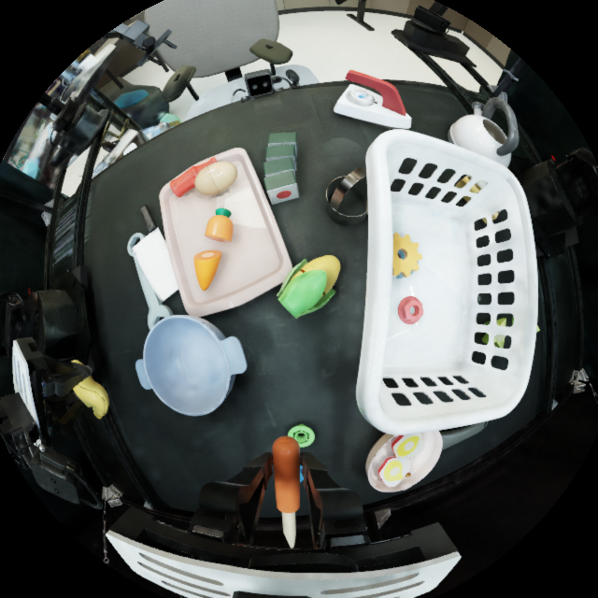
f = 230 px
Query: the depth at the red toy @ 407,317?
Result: 24.2cm
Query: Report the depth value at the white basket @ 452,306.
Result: 25.1cm
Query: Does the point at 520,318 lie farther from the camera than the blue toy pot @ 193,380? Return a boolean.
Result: False
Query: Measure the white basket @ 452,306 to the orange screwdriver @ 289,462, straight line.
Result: 26.5cm
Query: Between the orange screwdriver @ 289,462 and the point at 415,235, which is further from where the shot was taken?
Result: The point at 415,235
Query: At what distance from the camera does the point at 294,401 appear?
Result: 26.6cm
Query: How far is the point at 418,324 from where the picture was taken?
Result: 25.4cm
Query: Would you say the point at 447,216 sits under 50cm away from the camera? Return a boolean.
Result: True
